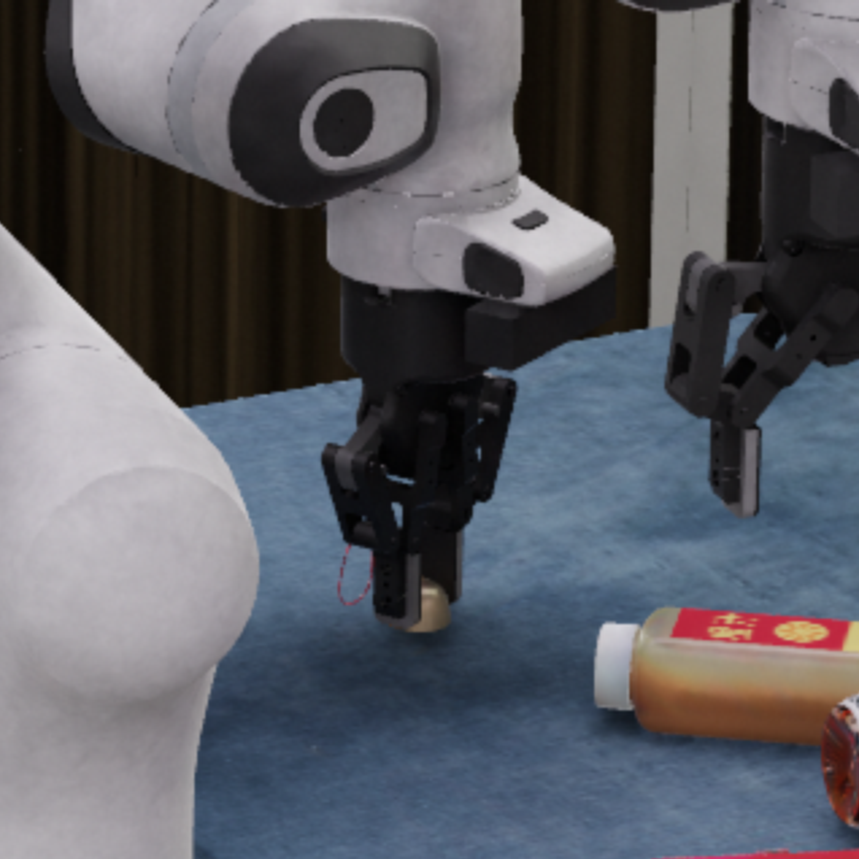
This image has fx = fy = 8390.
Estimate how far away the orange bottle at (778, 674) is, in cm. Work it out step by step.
Actual size ≈ 5.9 cm
Edge pixels: (773, 742), (783, 616)
Size in pixels = √((783 - 773)² + (742 - 616)²) = 126 px
Distance from the camera = focal length × actual size / size in pixels = 8390 × 5.9 / 126 = 392.9 cm
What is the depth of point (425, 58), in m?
3.76
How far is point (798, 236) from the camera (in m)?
3.20
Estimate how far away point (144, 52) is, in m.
3.77
